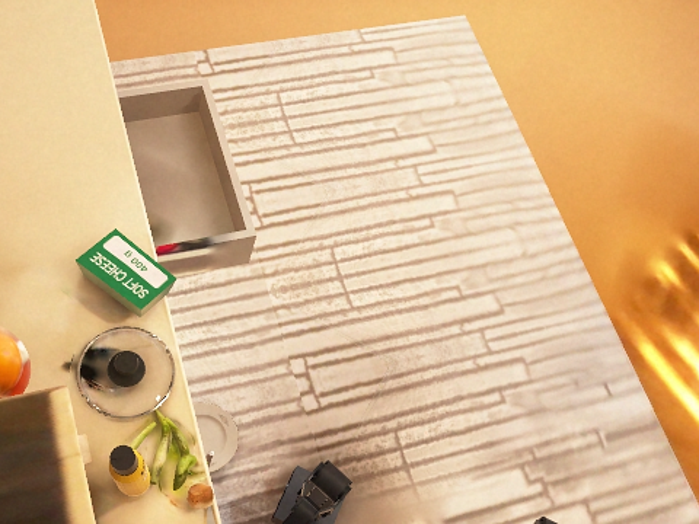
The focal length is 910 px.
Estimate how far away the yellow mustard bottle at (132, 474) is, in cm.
135.2
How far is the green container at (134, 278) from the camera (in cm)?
157.7
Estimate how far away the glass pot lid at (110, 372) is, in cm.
150.5
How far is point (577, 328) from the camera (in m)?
2.65
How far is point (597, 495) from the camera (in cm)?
242.6
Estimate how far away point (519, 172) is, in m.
2.87
